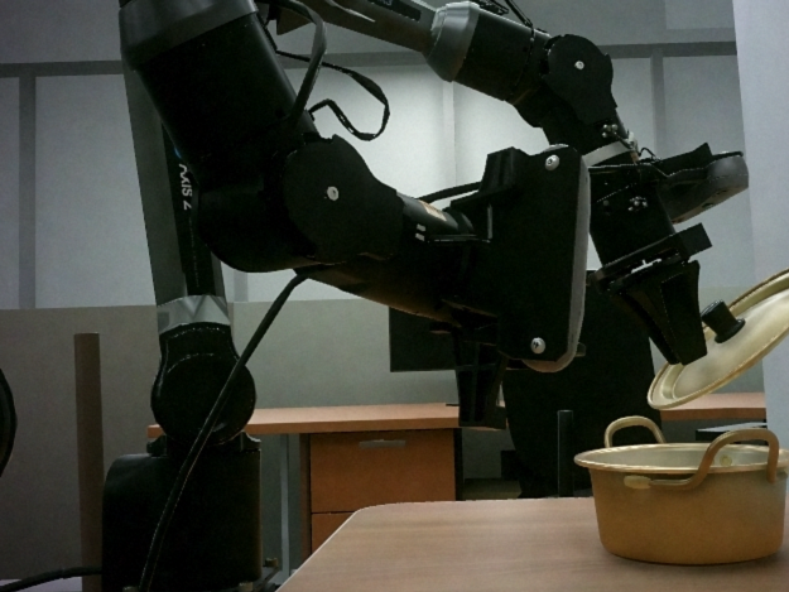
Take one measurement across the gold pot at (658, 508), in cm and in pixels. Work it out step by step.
Physical span ≈ 13.4 cm
Edges: (592, 485), (785, 502)
Span in pixels = sqrt((785 - 592)^2 + (502 - 485)^2) = 194 px
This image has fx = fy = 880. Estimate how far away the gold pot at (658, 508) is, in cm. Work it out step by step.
Distance = focal length * physical span / span in pixels = 880 * 13.4 / 194 = 60.8 cm
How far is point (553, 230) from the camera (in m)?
0.43
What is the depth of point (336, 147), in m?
0.39
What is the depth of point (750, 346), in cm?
63.2
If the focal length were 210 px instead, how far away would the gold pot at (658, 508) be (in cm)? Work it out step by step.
Distance = focal length * physical span / span in pixels = 210 * 13.4 / 194 = 14.5 cm
